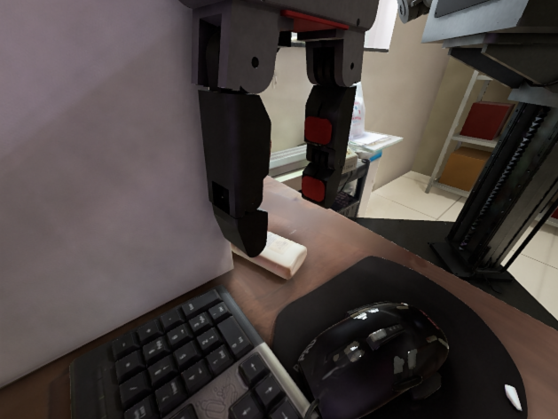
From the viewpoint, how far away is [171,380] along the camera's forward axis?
0.542ft

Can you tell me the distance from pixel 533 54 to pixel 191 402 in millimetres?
755

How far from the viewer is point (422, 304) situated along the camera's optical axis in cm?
24.4

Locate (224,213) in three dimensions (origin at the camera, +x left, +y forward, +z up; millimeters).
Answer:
(46, 191, -3)

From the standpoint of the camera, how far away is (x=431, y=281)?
270 millimetres

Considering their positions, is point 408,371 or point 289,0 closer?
point 289,0

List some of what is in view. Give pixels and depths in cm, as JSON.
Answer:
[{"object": "loose sheets", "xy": [365, 138], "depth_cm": 117.9}, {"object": "black gaming mouse", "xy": [376, 365], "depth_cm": 16.4}]

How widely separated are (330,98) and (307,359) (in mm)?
241

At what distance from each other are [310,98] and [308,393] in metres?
0.273

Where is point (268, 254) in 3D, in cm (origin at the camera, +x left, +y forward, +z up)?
(1.3, 27.5, -5.5)

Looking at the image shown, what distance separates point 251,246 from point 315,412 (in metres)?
0.131

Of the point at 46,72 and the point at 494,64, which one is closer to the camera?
the point at 46,72

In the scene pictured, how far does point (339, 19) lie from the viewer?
17.3 cm

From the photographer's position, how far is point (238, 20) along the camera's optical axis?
0.121 m

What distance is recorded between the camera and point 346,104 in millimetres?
230

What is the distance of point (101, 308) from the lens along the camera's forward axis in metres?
0.202

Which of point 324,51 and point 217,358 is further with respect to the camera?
point 324,51

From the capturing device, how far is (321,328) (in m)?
0.221
